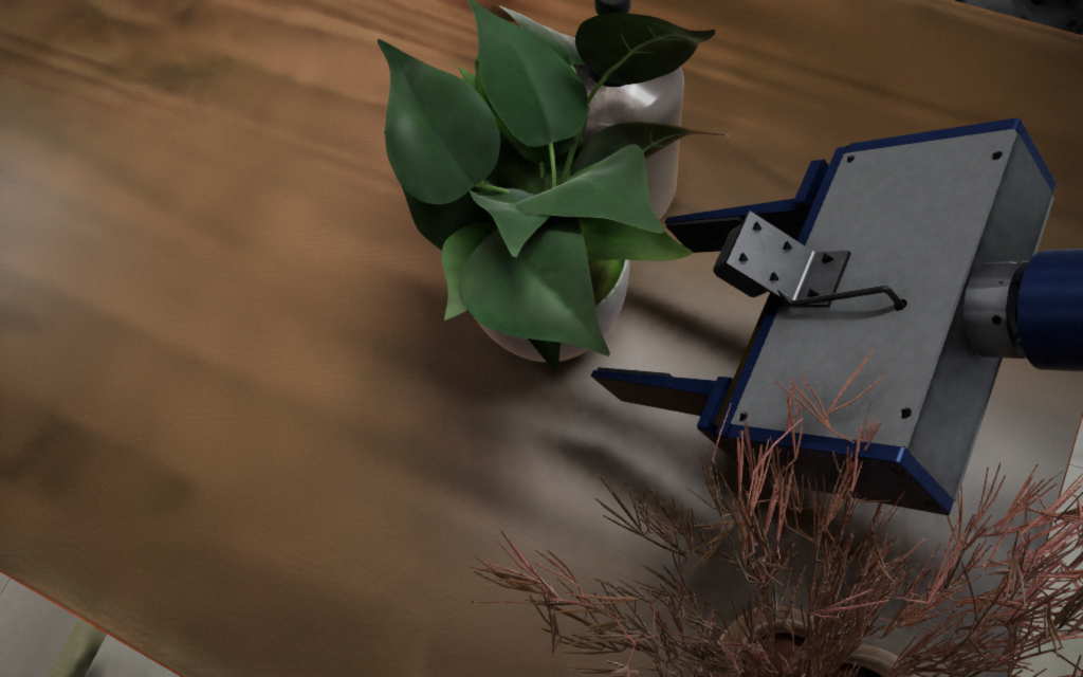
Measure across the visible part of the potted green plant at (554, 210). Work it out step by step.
Real size: about 17.4 cm
Opposite edges: (545, 26), (563, 360)
Size in pixels = sqrt((563 - 545)^2 + (360 - 26)^2) = 334 px
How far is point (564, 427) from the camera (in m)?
0.537
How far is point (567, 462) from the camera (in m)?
0.528
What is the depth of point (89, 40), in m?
0.694
